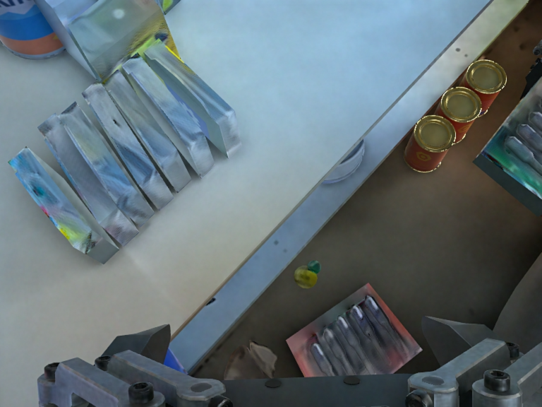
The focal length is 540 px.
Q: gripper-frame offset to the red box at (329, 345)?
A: 6.4 centimetres right, then 15.9 centimetres down, then 40.4 centimetres forward
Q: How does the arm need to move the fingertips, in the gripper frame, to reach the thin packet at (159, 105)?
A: 7.9 centimetres left, then 10.1 centimetres up, then 11.6 centimetres forward
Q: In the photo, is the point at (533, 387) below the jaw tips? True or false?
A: True
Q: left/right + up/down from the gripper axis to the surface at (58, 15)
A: 13.8 centimetres left, then 15.4 centimetres up
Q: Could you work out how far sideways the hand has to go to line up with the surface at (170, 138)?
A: 8.0 centimetres left
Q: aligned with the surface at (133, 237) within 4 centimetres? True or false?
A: False
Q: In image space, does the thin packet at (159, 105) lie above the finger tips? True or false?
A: True
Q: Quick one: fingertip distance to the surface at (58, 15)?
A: About 23.4 centimetres
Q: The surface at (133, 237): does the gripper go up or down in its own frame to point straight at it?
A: Up
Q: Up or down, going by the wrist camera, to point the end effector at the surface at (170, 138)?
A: Up
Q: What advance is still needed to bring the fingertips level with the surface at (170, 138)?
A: About 15.8 centimetres
